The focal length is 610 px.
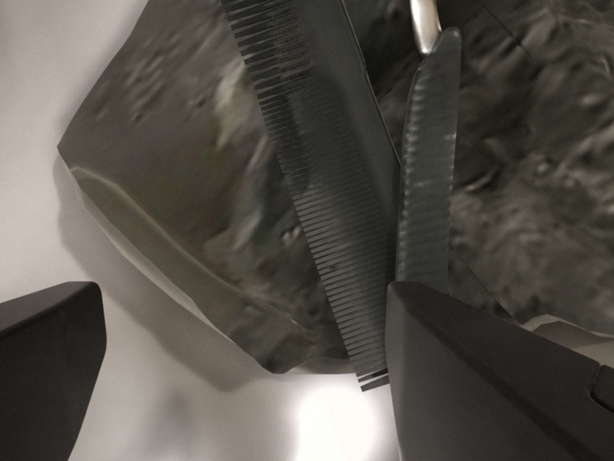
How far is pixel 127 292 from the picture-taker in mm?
205

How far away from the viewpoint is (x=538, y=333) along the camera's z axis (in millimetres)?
183

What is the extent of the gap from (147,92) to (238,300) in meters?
0.077

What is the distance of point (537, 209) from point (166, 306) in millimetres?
122

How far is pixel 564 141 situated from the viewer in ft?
0.513

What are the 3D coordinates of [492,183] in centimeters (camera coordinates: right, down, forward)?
(5.0, -1.3, 16.3)

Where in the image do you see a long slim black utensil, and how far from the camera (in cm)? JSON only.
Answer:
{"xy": [435, 186], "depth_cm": 15.8}

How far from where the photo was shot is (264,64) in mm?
168

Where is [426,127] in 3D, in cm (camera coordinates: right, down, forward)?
(3.1, -2.7, 16.0)

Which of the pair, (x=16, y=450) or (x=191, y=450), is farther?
(x=191, y=450)

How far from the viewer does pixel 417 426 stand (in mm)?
65

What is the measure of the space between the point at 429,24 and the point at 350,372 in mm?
102

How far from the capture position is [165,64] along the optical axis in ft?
0.620

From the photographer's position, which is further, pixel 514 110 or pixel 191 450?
pixel 191 450

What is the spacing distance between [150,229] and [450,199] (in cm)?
7.9

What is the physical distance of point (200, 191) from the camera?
0.615ft

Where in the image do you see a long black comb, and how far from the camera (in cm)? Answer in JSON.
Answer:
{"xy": [325, 117], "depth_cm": 16.7}

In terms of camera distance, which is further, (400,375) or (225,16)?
(225,16)

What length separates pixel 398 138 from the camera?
169mm
